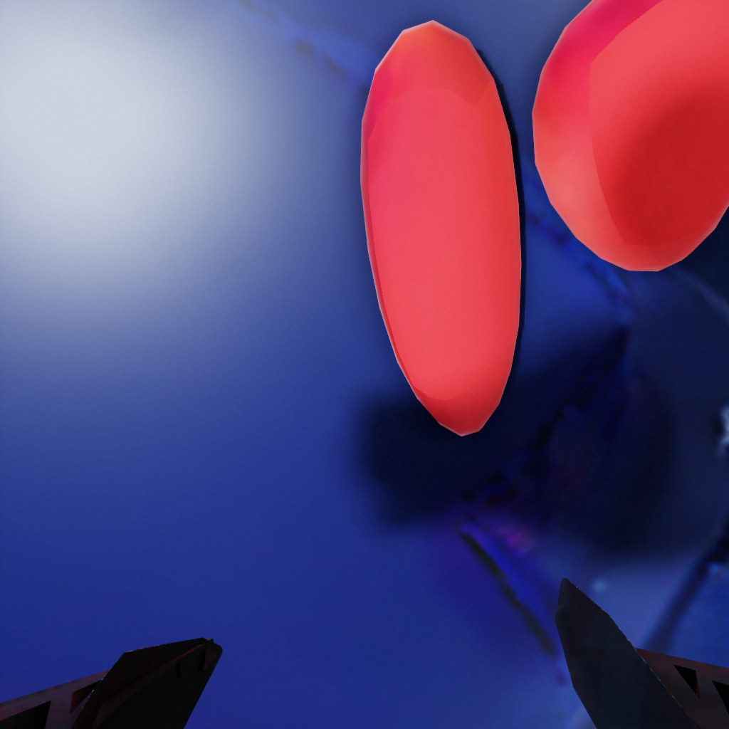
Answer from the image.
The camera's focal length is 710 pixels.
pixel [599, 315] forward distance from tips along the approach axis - 3.8 in
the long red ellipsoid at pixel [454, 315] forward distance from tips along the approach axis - 2.6 in
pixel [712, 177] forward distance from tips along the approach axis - 2.3 in
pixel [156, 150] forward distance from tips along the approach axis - 3.2 in
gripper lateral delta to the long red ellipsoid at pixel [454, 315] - Right by 0.8 in
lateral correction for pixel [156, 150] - Left by 2.4 in
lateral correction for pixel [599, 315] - Right
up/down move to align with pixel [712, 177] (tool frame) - Up by 3.3 in
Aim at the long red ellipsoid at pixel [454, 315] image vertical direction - Up
